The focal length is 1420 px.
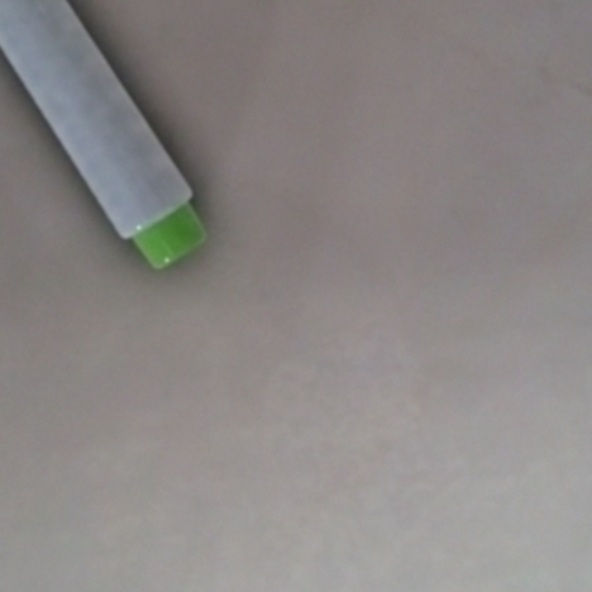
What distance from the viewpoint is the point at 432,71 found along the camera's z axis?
0.183 meters

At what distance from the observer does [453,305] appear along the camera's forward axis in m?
0.185

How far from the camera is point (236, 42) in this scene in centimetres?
17.9

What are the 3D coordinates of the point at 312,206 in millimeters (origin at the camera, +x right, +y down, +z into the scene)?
(2, -12, 182)

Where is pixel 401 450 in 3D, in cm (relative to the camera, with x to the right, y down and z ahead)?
(1.4, 2.0, 18.6)

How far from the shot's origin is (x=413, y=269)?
0.605ft

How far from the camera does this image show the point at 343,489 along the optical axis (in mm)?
185

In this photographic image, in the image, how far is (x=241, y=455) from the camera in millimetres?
183

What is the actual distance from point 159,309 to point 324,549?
0.038 metres

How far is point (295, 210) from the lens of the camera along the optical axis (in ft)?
0.596

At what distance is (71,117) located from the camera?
16.7cm

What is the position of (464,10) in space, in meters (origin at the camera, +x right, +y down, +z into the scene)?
(0.022, -0.037, 0.183)

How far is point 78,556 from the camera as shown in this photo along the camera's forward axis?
0.593 feet
